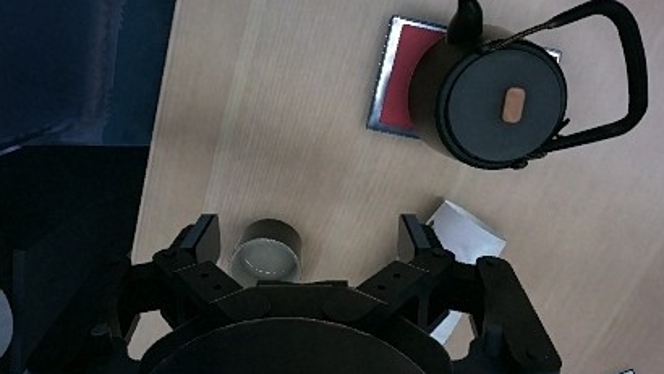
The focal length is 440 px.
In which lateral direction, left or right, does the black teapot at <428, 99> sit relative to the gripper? right
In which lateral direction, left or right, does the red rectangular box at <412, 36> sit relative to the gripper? right
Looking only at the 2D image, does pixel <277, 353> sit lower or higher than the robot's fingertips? lower
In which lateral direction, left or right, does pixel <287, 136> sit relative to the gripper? left
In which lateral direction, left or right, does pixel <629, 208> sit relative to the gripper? right
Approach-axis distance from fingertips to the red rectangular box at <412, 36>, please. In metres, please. roughly 0.124 metres
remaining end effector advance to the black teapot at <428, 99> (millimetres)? roughly 80 millimetres
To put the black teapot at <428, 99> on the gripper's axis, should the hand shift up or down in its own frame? up
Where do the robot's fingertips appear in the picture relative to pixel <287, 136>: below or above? below
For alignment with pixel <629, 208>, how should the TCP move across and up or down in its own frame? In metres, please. right: 0.258 metres and down: 0.047 metres
